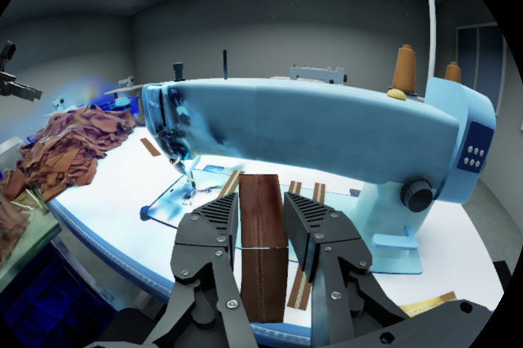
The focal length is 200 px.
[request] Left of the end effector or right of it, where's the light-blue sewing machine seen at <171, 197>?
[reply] For the light-blue sewing machine seen at <171, 197>, it's left.
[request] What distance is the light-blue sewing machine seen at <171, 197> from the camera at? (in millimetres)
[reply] Looks like 365 mm.
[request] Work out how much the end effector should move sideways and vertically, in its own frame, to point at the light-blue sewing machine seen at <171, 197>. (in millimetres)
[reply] Aligning the claw with the light-blue sewing machine seen at <171, 197> in the end effector's frame takes 159 mm left and 63 mm down.
